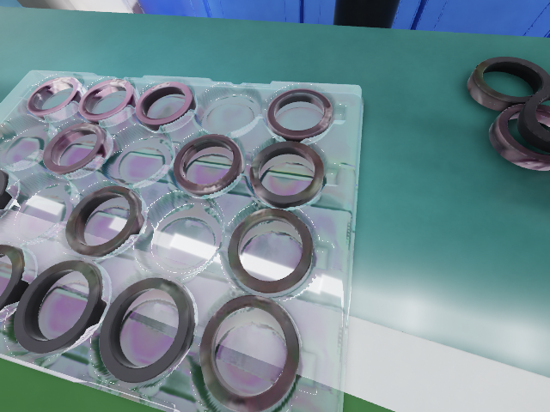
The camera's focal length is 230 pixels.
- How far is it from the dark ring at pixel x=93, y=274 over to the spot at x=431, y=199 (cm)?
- 24.3 cm
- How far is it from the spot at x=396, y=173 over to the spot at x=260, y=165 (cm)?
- 10.6 cm
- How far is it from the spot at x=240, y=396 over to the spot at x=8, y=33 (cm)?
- 55.8 cm
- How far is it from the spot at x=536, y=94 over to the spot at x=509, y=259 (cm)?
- 12.4 cm
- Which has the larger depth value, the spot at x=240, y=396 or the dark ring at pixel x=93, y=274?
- the dark ring at pixel x=93, y=274
